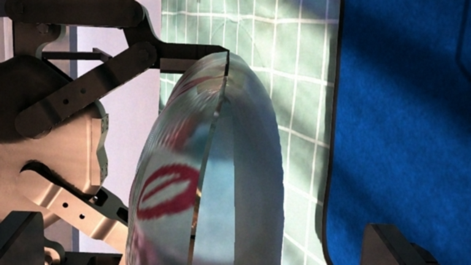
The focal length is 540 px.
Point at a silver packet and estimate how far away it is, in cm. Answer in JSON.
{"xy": [241, 194], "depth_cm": 11.8}
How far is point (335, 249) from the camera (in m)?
0.403
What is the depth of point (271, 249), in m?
0.131
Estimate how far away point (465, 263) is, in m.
0.296
